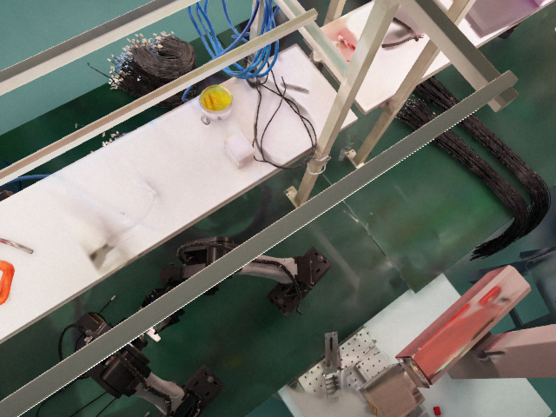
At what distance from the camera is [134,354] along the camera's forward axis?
3.155 ft

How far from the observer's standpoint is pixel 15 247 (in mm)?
1103

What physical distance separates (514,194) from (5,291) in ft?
5.32

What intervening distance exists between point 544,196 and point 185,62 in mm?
1350

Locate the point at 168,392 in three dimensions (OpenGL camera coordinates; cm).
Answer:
(-24.5, -41.2, -109.2)

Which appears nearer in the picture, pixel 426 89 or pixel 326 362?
pixel 326 362

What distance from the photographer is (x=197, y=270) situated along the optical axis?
1.14m

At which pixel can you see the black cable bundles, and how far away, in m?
(533,179), 1.770 m

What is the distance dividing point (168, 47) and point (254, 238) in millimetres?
1252

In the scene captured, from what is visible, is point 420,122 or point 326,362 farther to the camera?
point 420,122

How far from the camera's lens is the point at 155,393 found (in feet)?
3.39

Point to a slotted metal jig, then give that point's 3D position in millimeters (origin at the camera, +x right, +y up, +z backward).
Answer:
(331, 380), at (166, -534, -1515)

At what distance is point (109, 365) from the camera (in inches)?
37.78

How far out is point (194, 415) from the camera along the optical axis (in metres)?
1.22

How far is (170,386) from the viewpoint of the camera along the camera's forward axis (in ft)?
3.69

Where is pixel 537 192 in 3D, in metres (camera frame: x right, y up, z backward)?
(0.938, 0.058, -1.762)

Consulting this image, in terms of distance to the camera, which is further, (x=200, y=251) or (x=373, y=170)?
(x=200, y=251)

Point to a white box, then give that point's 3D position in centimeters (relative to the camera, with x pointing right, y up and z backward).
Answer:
[239,145], at (-9.5, 15.5, -119.8)

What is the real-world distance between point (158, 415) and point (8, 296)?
492mm

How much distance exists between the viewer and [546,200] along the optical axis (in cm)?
178.3
